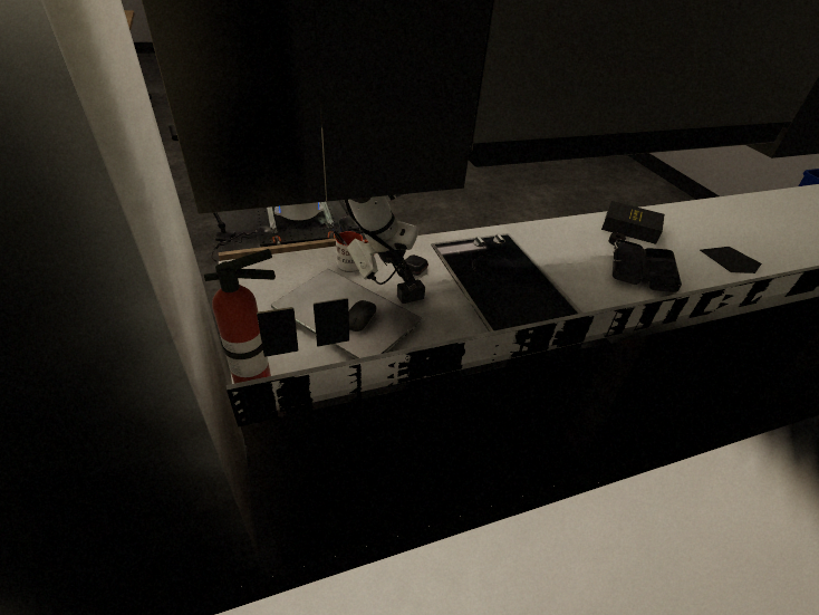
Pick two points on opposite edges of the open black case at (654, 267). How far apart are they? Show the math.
Actual span ≈ 21.1 cm
Opposite edges: (613, 259), (679, 273)
Apparent span = sqrt((679 - 613)^2 + (273 - 259)^2) = 67 px
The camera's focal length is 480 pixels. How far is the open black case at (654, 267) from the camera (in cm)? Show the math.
Distance from the camera = focal length * actual span / apparent span = 480 * 21.1 / 67 = 151.2 cm
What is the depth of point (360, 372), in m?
1.130
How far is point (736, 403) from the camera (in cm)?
217.7
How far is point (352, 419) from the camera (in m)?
1.240
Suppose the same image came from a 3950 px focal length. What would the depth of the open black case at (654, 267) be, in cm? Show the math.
Distance from the camera = focal length * actual span / apparent span = 3950 * 21.1 / 67 = 1244.0 cm
